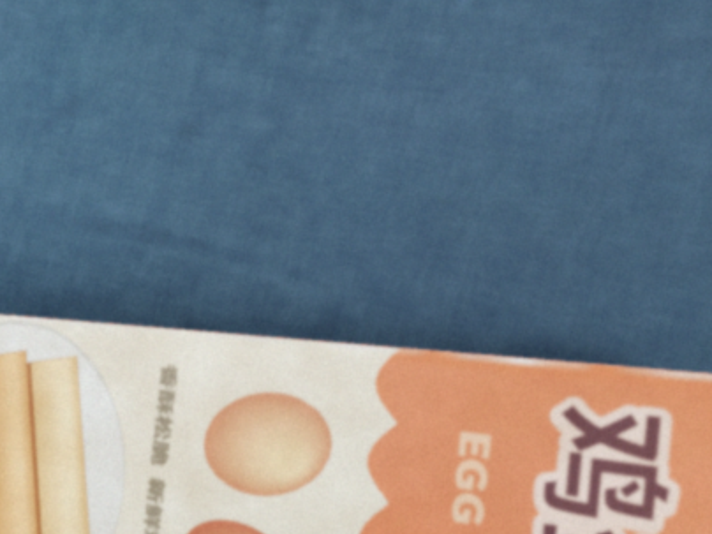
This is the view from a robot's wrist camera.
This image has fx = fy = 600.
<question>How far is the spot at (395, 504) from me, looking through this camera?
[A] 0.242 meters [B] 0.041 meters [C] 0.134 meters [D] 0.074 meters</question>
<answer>C</answer>
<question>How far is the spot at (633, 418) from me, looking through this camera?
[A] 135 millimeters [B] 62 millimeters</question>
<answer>A</answer>
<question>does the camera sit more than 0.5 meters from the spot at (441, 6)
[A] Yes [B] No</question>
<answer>B</answer>
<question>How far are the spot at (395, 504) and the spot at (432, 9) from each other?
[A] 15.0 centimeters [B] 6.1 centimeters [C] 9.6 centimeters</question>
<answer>A</answer>
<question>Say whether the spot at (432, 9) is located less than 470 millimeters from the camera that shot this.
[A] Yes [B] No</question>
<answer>A</answer>
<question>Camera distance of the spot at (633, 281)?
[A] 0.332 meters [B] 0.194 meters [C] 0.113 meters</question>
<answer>B</answer>
